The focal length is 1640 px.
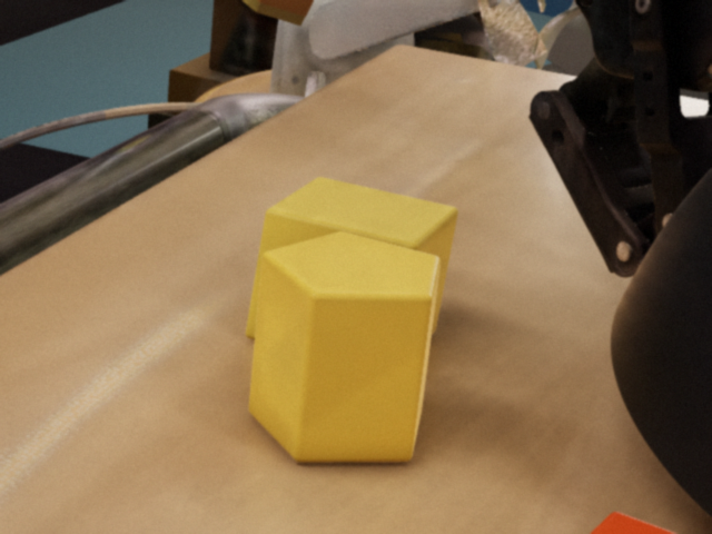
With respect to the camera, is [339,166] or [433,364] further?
[339,166]

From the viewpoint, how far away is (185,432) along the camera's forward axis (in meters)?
0.36

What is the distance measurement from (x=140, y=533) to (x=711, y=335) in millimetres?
117

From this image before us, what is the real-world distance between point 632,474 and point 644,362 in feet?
0.11

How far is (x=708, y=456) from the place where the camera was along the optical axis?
1.033 ft

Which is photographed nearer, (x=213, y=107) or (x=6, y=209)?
(x=6, y=209)

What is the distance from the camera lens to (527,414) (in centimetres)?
38.4

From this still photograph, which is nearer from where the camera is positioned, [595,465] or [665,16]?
[595,465]

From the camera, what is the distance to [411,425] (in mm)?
350

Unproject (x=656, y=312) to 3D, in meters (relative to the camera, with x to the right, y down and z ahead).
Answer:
(0.062, 0.009, 0.339)

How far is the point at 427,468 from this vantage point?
0.35m

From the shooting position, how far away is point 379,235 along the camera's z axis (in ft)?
1.28

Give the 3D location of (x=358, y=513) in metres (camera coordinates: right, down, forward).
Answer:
(0.001, 0.050, 0.333)

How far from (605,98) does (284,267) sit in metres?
0.14

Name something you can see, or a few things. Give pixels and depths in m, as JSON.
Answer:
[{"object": "yellow block", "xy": [349, 335], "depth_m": 0.339}]

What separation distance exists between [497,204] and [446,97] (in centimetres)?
12.8

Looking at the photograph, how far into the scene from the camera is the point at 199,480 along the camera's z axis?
33.9 centimetres

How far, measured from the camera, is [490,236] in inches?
19.61
